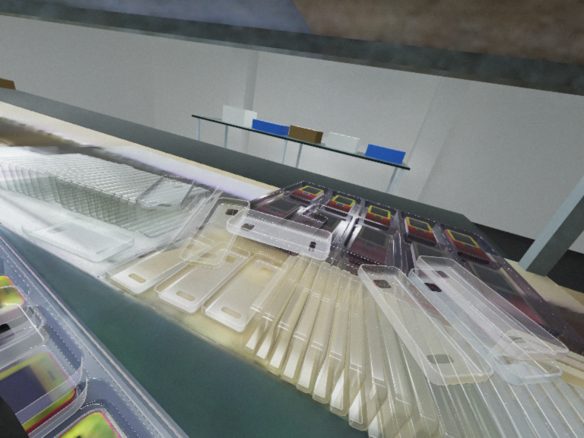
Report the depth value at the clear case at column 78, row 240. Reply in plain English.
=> From where the picture was taken, the clear case at column 78, row 240 is about 291 millimeters away.
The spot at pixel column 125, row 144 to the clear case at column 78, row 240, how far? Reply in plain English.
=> The vector from the spot at pixel column 125, row 144 to the clear case at column 78, row 240 has a length of 715 millimeters.
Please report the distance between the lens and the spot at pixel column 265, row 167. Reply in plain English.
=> The distance from the camera to the spot at pixel column 265, row 167 comes out to 950 millimeters.
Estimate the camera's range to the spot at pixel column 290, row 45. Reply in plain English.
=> The depth of the spot at pixel column 290, row 45 is 497 millimeters.
